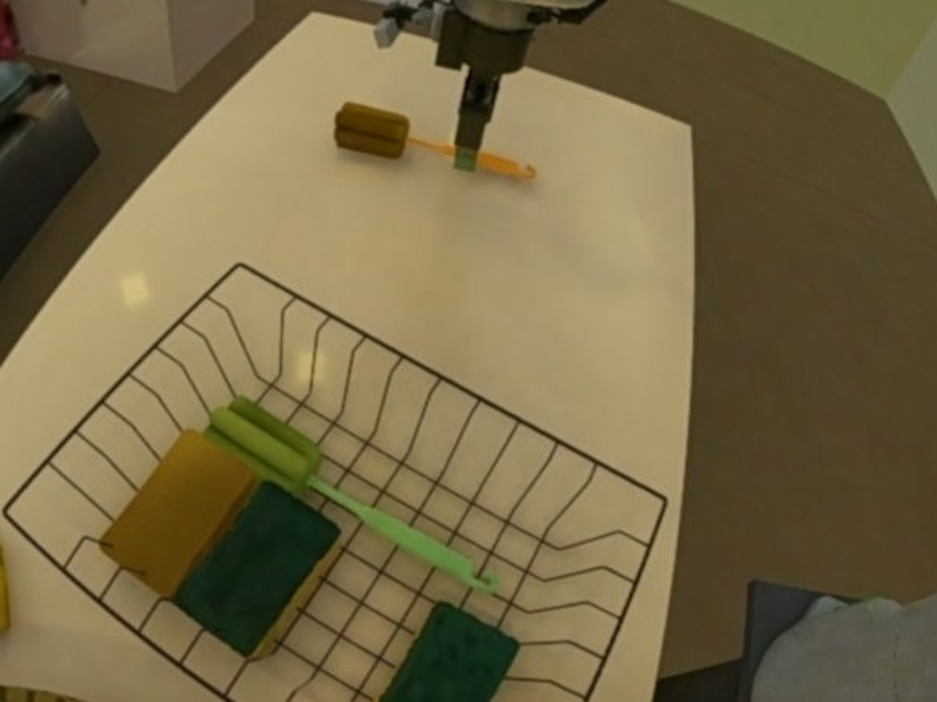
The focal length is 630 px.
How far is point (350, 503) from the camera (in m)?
0.431
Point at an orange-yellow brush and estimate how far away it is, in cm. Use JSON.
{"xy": [371, 134], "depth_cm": 67.1}
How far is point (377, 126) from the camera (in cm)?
66.0
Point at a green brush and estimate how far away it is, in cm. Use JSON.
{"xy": [256, 434], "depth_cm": 42.3}
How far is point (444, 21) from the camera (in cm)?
54.0
